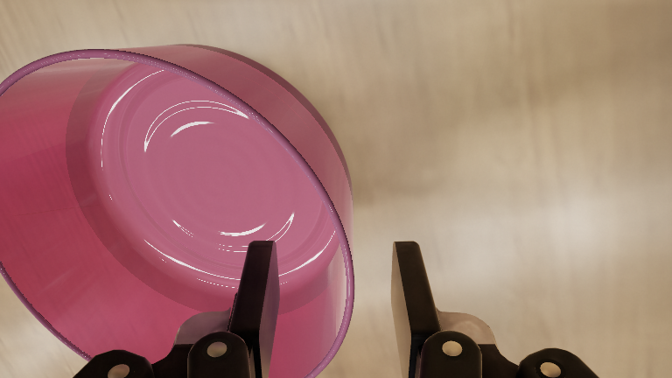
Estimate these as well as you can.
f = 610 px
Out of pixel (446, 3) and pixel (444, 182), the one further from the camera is pixel (444, 182).
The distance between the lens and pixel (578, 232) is 19 cm.
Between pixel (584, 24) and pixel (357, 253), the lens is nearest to pixel (584, 24).
